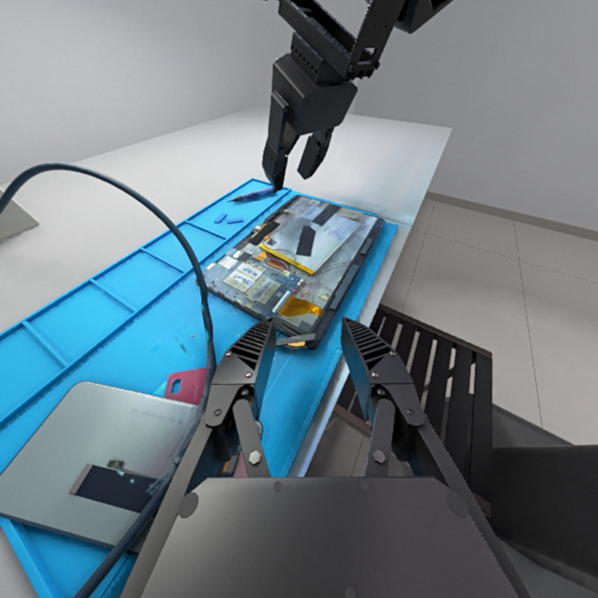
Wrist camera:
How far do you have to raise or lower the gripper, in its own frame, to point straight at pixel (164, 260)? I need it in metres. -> 0.019 metres up
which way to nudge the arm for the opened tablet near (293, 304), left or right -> left
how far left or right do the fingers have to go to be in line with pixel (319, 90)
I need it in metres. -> 0.012 metres to the right
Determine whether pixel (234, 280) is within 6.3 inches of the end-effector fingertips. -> yes
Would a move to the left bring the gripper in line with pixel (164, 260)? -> yes
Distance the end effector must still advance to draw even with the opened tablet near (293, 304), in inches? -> 2.0 inches
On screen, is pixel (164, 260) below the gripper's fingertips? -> no
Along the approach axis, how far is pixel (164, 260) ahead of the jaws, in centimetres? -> 11.4 centimetres
